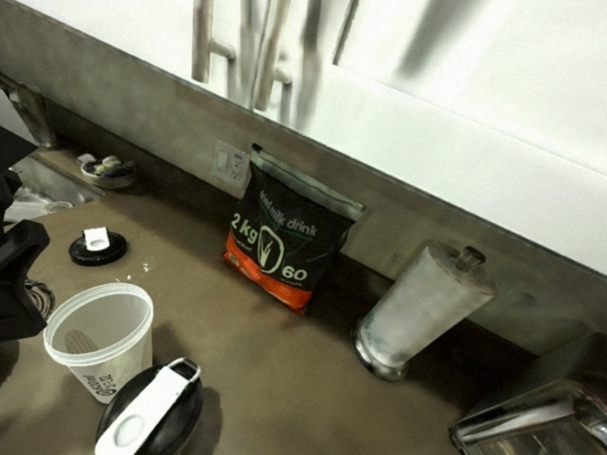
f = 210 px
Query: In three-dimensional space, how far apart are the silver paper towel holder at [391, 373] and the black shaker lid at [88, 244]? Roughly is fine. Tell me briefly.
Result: Approximately 28 in.
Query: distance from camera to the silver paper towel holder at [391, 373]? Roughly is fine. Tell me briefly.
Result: Around 19 in.
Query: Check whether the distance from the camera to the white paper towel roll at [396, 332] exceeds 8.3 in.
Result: Yes
